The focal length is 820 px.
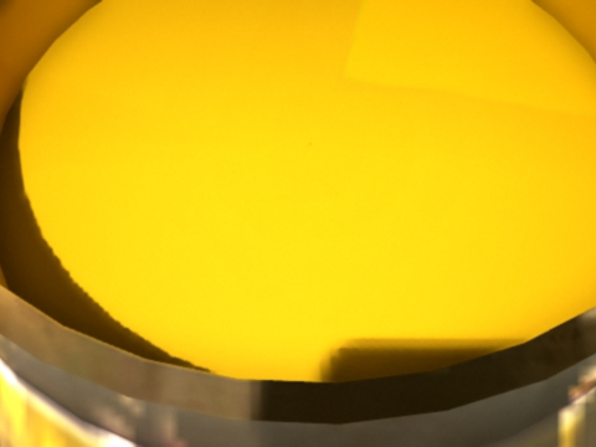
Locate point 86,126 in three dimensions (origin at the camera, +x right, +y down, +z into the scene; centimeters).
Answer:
(-2.2, -1.0, 8.5)

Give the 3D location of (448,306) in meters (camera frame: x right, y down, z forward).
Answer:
(0.013, 0.007, 0.073)

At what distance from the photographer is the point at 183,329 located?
7.3cm

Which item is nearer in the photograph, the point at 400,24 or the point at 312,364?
the point at 312,364

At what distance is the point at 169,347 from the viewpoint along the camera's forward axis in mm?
72

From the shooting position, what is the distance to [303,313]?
73 mm

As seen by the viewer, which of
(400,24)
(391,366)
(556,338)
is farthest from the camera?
(400,24)

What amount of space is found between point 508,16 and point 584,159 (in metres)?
0.021

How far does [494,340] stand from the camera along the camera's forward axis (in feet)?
0.234

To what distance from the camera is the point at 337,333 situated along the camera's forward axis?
7.2cm

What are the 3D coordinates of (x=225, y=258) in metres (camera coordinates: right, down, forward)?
(-0.007, 0.003, 0.076)

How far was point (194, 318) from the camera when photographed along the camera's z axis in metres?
0.073

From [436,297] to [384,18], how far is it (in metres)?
0.036

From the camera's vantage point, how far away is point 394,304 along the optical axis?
74mm

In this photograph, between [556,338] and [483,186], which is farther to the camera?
[483,186]

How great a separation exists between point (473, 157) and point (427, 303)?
0.057ft

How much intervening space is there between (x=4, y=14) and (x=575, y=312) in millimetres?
63

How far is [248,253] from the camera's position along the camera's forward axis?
0.251 feet

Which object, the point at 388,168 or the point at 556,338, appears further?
the point at 388,168

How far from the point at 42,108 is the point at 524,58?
0.171ft

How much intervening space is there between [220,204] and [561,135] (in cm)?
3.5

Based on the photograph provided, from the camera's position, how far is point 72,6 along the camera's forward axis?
0.092 metres

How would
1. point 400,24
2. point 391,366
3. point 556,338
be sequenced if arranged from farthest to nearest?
point 400,24, point 391,366, point 556,338
